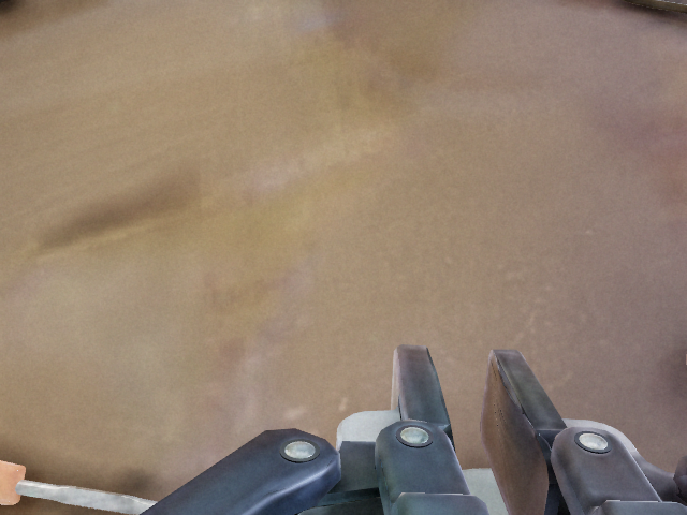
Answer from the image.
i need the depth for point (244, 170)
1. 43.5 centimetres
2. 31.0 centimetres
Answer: 2
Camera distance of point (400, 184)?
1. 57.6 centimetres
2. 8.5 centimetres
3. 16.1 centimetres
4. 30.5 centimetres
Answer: 4
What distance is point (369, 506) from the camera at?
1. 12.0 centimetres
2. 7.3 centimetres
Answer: 1
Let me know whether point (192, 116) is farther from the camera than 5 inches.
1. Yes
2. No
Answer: 1
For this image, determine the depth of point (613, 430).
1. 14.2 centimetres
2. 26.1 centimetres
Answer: 1
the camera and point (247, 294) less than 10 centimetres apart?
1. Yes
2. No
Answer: 2
